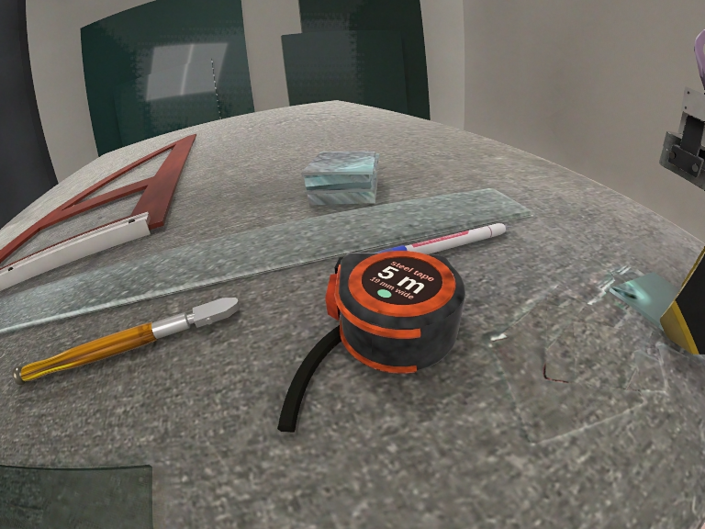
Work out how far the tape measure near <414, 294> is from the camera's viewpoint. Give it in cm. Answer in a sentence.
The tape measure near <414, 294> sits about 14.2 centimeters away.
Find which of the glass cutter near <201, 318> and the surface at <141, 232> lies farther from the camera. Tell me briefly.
The surface at <141, 232>, by depth.
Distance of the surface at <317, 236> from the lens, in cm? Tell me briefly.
Around 25.8 centimeters.
